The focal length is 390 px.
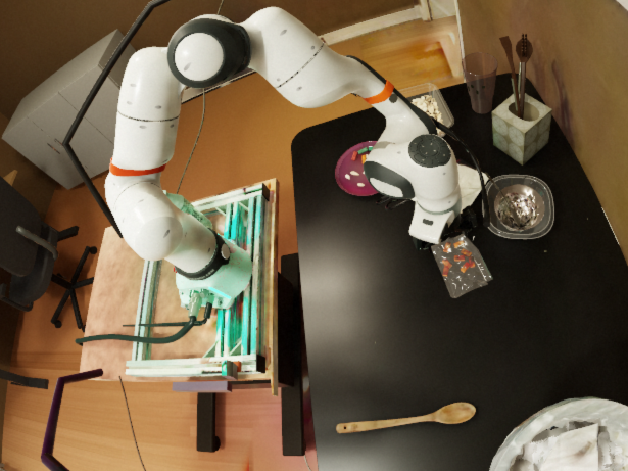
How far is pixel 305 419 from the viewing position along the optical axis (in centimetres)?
150.6

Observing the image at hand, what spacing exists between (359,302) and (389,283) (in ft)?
0.276

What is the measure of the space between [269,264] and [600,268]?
0.818m

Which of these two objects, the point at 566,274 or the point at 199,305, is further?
the point at 199,305

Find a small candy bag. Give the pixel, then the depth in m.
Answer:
(468, 264), 0.833 m

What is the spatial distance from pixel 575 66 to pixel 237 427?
180.0 cm

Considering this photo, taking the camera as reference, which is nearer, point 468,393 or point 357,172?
point 468,393

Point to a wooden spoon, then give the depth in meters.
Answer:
[469, 411], 0.710 meters

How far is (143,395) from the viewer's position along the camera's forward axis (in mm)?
1832

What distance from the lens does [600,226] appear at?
0.770m

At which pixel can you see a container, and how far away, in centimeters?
[533, 208], 81.7 centimeters

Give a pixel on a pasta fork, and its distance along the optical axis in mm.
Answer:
[526,51], 773 mm

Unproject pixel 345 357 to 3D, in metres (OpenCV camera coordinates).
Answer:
(0.072, 0.279, 0.870)

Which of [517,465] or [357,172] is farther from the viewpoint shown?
[357,172]

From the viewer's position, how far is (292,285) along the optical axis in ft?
5.559

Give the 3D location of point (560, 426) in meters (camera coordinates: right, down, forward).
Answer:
(0.388, 0.304, 0.485)

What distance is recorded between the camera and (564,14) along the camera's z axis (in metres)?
0.671

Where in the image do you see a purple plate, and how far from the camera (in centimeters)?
[344,169], 111.2 centimeters

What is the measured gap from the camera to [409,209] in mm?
983

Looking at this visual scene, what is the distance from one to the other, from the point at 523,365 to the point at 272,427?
1.166m

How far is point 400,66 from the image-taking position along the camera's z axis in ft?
7.366

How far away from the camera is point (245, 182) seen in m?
2.239

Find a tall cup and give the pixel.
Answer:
(480,81)
